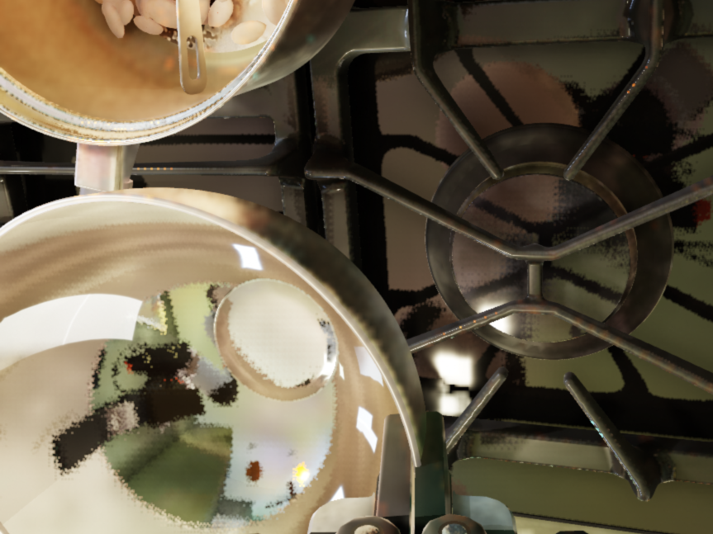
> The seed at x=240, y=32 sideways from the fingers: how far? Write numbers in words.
Left by eighty millimetres.
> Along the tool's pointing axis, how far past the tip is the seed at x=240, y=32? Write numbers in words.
One hundred eighty-eight millimetres.
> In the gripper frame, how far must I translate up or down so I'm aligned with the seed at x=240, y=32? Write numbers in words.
Up by eighty-eight millimetres.
